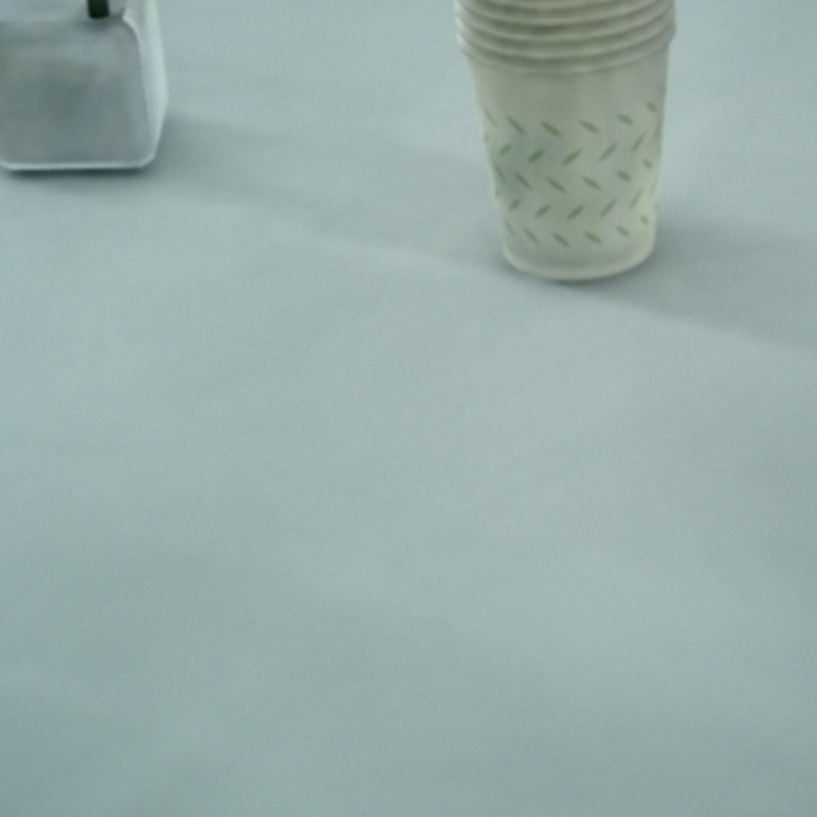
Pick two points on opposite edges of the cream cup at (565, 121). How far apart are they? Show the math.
Physical size ≈ 6.4 cm
Edges: (478, 121), (663, 121)
Size in pixels = 663 - 478 = 185 px
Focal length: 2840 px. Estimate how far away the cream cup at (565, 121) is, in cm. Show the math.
Depth = focal length × physical size / size in pixels = 2840 × 6.4 / 185 = 98.2 cm
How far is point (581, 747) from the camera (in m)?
0.76
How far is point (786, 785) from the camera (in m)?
0.73
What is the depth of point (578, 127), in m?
0.96
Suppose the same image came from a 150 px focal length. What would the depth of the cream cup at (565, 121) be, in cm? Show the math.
Depth = focal length × physical size / size in pixels = 150 × 6.4 / 185 = 5.2 cm
